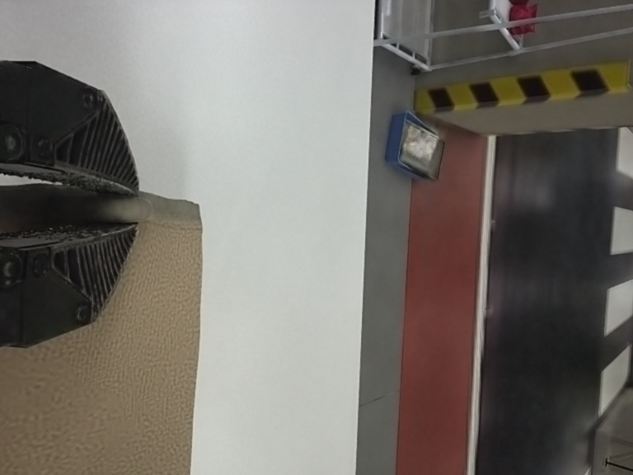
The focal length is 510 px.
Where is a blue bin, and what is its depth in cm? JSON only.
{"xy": [415, 153], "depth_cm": 206.8}
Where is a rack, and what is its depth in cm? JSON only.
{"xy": [407, 30], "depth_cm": 197.9}
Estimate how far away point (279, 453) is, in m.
0.489
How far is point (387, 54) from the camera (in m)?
2.031
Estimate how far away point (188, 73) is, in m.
0.383
